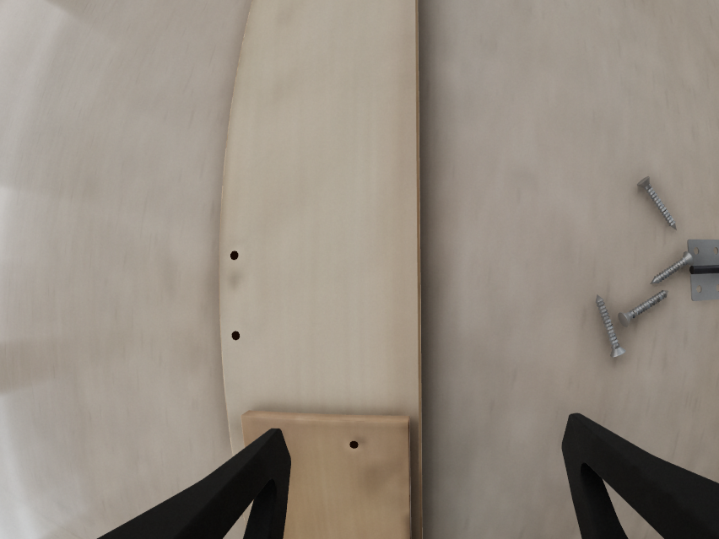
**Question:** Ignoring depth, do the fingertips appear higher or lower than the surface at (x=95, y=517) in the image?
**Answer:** higher

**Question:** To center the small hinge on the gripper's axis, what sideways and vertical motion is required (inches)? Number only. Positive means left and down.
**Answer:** (-5.5, -1.1)

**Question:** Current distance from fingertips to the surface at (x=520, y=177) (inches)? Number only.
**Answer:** 4.5

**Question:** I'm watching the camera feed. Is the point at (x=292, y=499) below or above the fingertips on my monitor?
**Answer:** below

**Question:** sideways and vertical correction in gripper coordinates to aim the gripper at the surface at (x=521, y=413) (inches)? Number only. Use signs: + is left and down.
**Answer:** (-1.7, +1.2)

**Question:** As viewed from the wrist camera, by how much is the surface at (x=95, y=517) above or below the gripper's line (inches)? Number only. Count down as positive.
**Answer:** +4.5

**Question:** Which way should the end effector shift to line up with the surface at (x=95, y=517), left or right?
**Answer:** left

